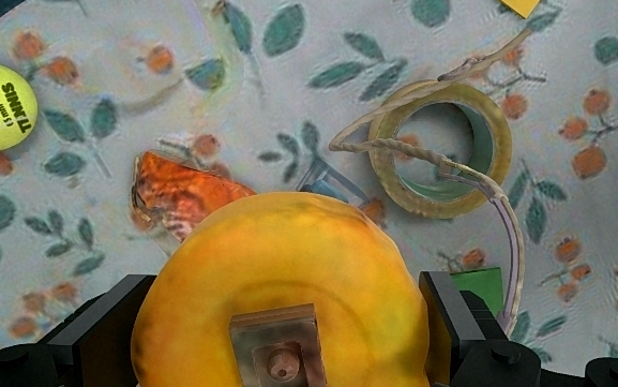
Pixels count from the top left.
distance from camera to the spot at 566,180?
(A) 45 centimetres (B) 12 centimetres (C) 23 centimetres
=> A
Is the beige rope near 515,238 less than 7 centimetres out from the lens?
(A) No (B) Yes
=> A
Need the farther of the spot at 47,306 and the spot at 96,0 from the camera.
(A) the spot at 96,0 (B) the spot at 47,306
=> B
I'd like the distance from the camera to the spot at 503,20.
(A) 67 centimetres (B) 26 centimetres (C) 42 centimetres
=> C
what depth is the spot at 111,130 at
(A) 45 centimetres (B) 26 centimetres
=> A
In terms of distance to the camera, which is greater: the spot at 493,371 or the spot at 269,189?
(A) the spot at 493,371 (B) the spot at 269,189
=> B
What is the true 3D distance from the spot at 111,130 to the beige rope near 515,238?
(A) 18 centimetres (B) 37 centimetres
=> B
